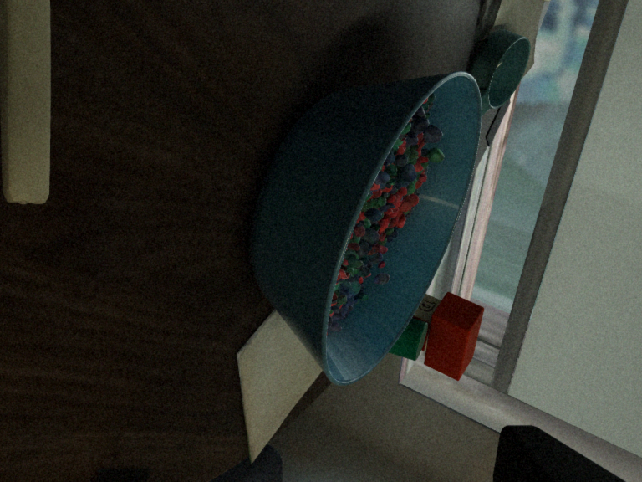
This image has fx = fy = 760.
Range to the red block at (449,328)?
A: 0.359 m
B: 0.555 m
C: 0.857 m
=> B
quick q: the teal measuring scoop at (500,83) farther from cam than the blue bowl at (310,187)?
A: Yes
B: No
=> A
What depth does the camera see the spoon at (18,187) at?
A: 0.149 m
B: 0.069 m
C: 0.102 m
D: 0.219 m
=> A
How far is it from the blue bowl at (310,187) over to the teal measuring scoop at (500,83)?
A: 0.342 m
B: 0.582 m
=> A
How far does pixel (481,455) lie from the point of view of this shot?
A: 0.889 m
B: 1.730 m
=> B
